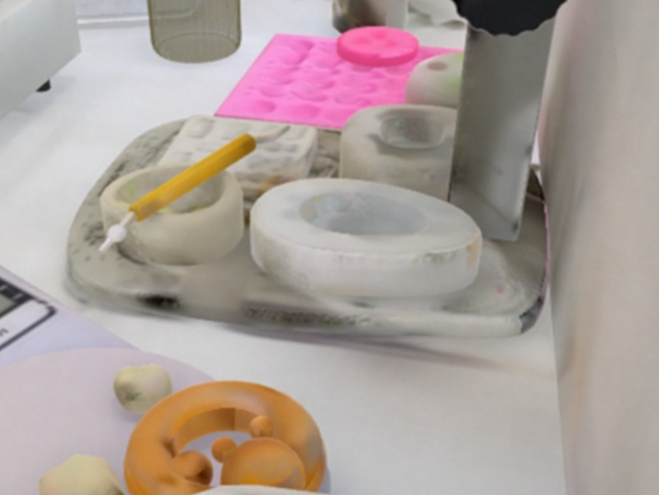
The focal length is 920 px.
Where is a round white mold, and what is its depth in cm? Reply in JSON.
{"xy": [399, 241], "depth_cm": 38.2}
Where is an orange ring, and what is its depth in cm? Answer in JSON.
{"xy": [154, 439], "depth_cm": 28.5}
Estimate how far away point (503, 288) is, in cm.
39.4
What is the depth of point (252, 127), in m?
0.491
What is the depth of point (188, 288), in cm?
39.9
